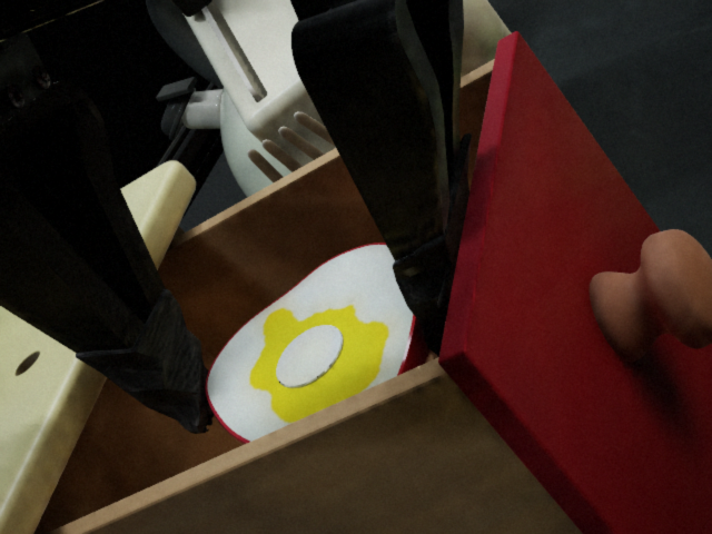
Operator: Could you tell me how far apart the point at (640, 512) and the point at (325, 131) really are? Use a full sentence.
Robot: The 3D distance between the point at (640, 512) and the point at (325, 131) comes to 15.4 centimeters.
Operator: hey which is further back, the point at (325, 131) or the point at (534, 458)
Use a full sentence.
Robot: Of the point at (325, 131) and the point at (534, 458), the more remote from the camera is the point at (325, 131).
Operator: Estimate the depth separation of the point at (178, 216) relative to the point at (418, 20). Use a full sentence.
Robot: In this image, the point at (178, 216) is behind the point at (418, 20) by roughly 9.2 centimeters.
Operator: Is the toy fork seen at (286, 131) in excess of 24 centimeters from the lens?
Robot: yes
